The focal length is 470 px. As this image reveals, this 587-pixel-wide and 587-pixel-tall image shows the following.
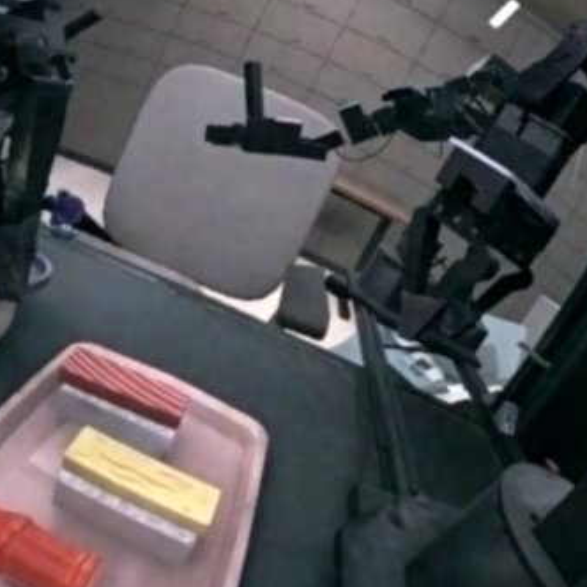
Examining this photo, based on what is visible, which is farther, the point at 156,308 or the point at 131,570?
the point at 156,308

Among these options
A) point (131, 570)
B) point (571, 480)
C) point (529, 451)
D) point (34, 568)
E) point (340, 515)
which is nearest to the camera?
point (34, 568)

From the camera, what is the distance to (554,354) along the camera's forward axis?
469 millimetres

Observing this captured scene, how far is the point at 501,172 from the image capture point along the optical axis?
21.2 centimetres

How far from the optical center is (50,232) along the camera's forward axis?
1.490ft

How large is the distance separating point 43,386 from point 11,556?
0.418 feet

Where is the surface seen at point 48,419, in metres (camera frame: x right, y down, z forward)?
(-0.141, 0.068, 0.235)

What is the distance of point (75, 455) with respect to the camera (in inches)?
7.41

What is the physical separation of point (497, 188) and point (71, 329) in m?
0.30

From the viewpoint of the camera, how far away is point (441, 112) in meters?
0.29

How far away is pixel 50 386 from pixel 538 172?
12.67 inches

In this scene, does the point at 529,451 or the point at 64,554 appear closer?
the point at 64,554

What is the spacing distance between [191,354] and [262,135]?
35.5 centimetres

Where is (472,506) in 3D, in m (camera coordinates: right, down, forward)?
(0.089, 0.102, 0.200)

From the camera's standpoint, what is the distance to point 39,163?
0.14 metres

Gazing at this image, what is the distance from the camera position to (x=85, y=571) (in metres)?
0.14

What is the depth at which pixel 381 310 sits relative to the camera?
0.62 m
